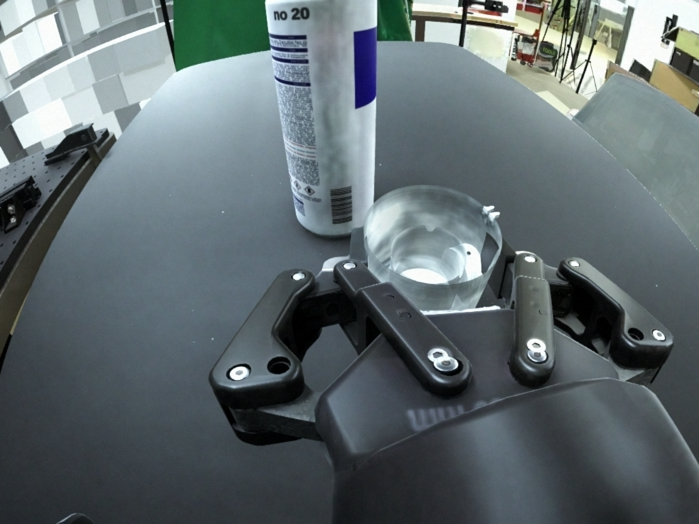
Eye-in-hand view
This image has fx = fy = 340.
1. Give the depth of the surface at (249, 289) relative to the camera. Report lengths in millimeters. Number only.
215
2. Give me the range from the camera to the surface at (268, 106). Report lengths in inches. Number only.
16.3
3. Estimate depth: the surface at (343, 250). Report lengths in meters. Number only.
0.236
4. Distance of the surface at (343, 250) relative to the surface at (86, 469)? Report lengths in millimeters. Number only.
227
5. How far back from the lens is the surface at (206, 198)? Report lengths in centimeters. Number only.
28.3
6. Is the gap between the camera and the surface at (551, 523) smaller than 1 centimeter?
No
